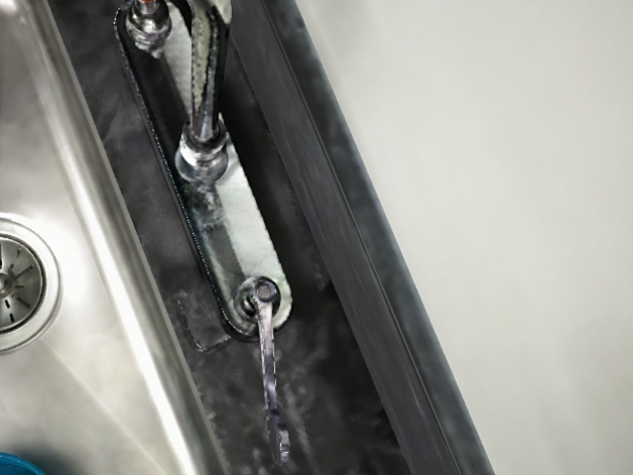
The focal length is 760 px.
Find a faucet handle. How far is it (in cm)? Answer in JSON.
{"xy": [281, 456], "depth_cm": 40.6}
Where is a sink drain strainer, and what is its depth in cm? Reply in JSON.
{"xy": [14, 286], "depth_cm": 67.8}
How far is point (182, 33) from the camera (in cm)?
52.6
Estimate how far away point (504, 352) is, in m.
0.35
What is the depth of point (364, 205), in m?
0.43
